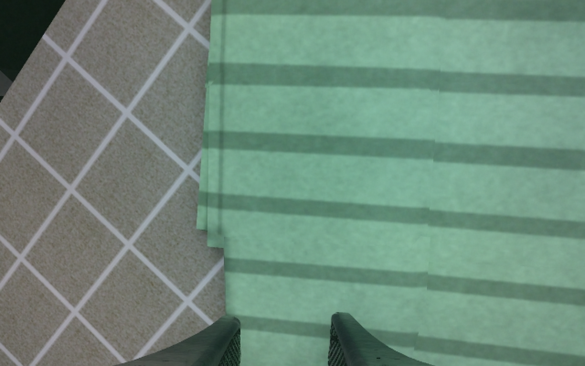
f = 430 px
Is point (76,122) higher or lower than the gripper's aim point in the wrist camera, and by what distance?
Up: 0.075 m.
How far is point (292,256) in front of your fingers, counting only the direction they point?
0.039 m.
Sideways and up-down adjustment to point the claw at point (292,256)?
Right: 0.003 m, up: 0.019 m.
